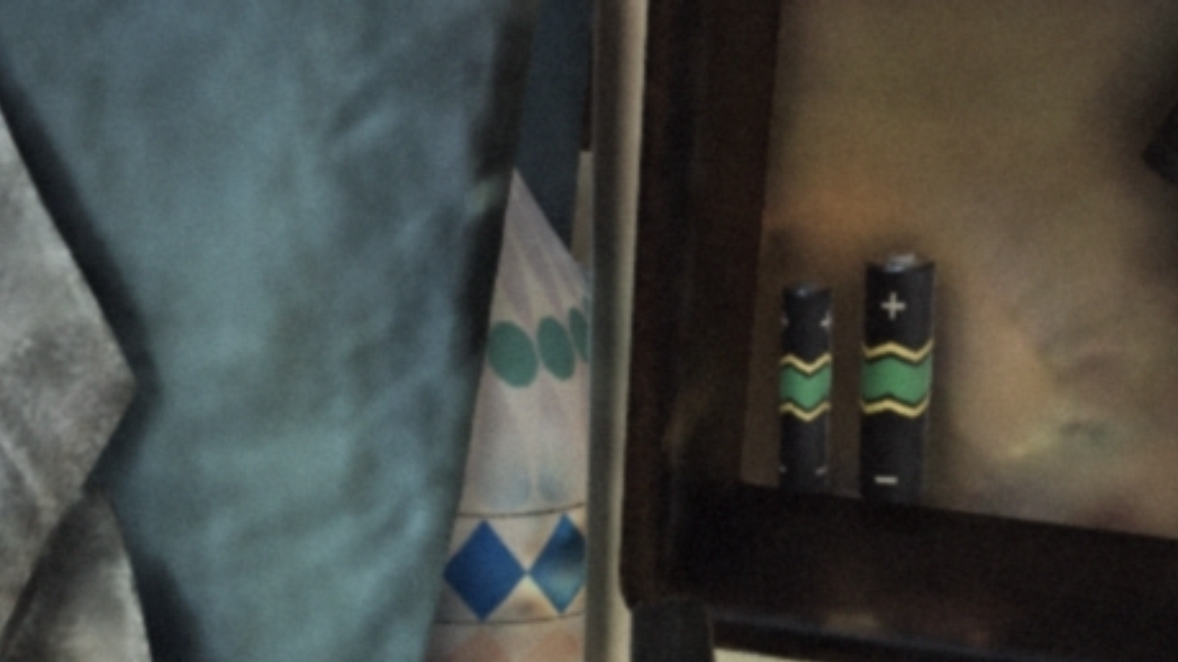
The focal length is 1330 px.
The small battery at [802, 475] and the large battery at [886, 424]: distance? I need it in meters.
0.021 m
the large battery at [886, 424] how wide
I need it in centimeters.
1.2 cm
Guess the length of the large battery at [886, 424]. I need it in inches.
2.0 in
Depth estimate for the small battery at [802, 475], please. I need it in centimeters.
26.7 cm
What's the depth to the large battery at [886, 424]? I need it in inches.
10.1 in
